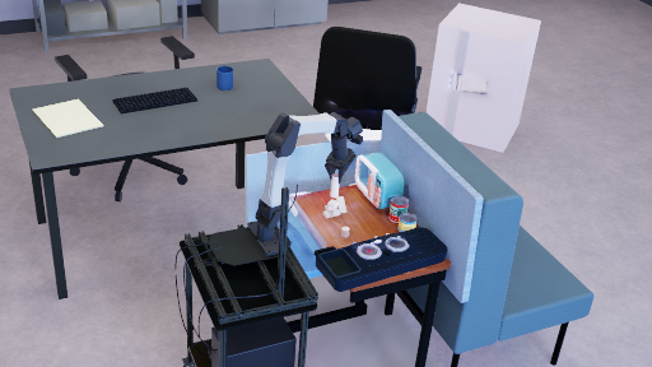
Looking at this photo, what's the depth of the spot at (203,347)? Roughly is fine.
About 3.3 metres.
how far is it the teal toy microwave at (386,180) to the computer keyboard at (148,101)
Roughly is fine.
About 1.3 metres.
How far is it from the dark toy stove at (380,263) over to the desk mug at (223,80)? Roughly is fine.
About 1.4 metres.
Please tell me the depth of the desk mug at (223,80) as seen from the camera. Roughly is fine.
About 3.9 metres.
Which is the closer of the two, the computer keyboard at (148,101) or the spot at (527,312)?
The spot at (527,312).
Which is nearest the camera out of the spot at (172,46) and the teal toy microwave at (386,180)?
The teal toy microwave at (386,180).
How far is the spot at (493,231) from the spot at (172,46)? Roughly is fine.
About 2.3 metres.
